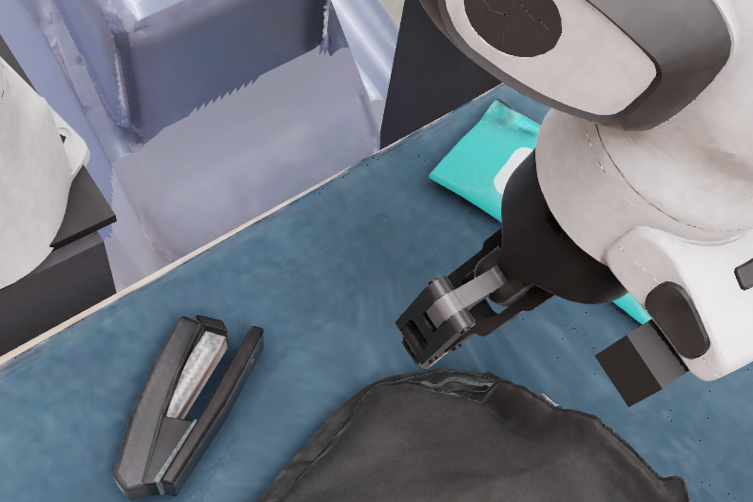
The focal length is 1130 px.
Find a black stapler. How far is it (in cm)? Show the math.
Position in the image: (151, 439)
Edges: (133, 500), (224, 325)
Span in pixels = √((224 - 133)² + (500 - 325)²) = 197 px
Real span ≈ 12.6 cm
Distance from the camera = focal length · real span / span in pixels = 1130 · 12.6 / 197 = 72.3 cm
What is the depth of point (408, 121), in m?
1.147
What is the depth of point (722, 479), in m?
0.779
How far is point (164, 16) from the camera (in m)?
0.843
